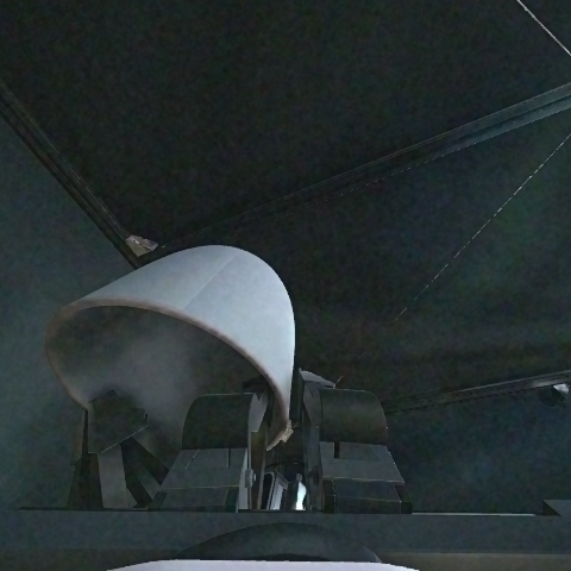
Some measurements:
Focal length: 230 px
gripper pushed 0.07 m where it points... still short of the spot at (440, 119)? Answer yes or no. yes
gripper pushed 0.24 m where it points... still short of the spot at (510, 162)? Answer yes or no. no
gripper pushed 0.3 m where it points... still short of the spot at (334, 119)? Answer yes or no. no
